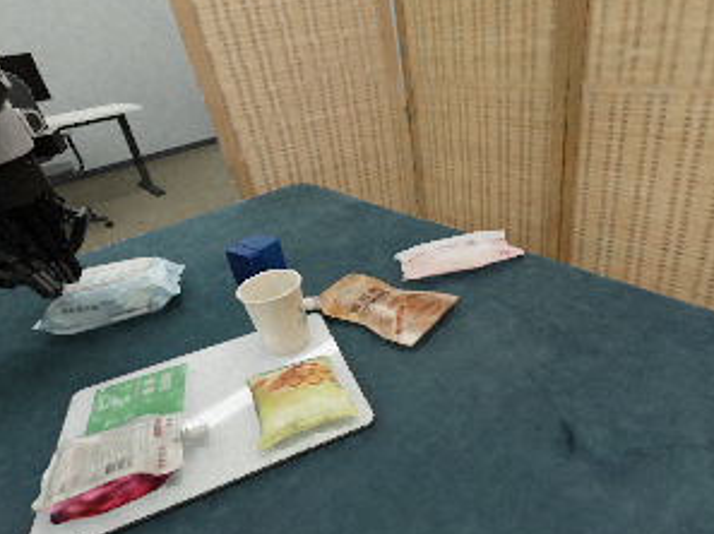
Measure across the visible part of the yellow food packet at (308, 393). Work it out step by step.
Physical span: about 8.5 cm
Opposite edges: (254, 413), (338, 382)
Span in pixels = sqrt((338 - 254)^2 + (413 - 382)^2) = 90 px
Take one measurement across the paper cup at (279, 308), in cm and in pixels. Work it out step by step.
Physical span: about 10.4 cm
Opposite edges: (262, 273), (300, 350)
Span in pixels = sqrt((300 - 262)^2 + (350 - 273)^2) = 86 px
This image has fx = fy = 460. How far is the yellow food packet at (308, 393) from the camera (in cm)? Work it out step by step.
Distance from the camera = focal length * physical span / span in pixels = 460 * 8.5 / 90 = 43.4 cm
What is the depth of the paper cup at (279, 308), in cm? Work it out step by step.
Distance from the camera = focal length * physical span / span in pixels = 460 * 10.4 / 86 = 55.6 cm
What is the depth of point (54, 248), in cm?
57.6
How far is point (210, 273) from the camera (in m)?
0.780
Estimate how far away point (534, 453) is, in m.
0.388
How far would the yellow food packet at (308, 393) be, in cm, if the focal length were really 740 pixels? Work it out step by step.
Distance from the camera = focal length * physical span / span in pixels = 740 * 8.5 / 90 = 69.9 cm
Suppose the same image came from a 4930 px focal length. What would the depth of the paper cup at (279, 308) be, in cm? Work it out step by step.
Distance from the camera = focal length * physical span / span in pixels = 4930 * 10.4 / 86 = 596.2 cm
